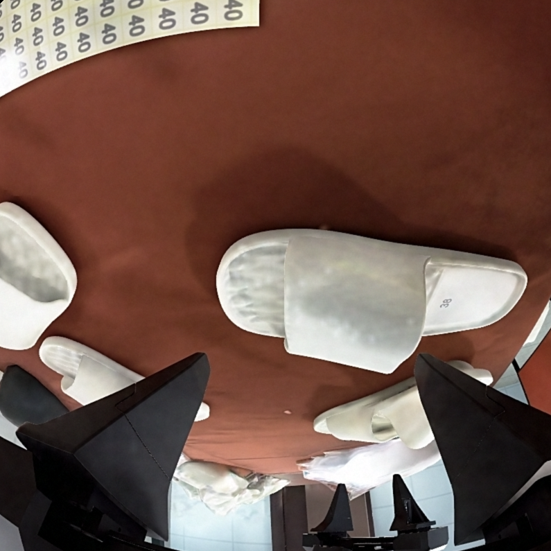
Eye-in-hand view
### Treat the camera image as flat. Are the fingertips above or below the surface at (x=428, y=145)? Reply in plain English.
In the camera image, the fingertips are below the surface at (x=428, y=145).

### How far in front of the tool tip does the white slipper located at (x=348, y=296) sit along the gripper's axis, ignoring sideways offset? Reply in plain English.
For the fingertips to be even with the white slipper located at (x=348, y=296), the arm must advance 36 mm.

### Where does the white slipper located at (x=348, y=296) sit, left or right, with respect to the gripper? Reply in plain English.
The white slipper located at (x=348, y=296) is positioned to the gripper's right.

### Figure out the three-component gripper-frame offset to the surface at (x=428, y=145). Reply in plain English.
Your fingertips get to the surface at (x=428, y=145) if you move the hand 59 mm to the right, 83 mm up and 63 mm forward.

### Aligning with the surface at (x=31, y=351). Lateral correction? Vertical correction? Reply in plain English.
In the wrist camera view, aligning the jaws with the surface at (x=31, y=351) takes a move of 355 mm to the left and 96 mm down.

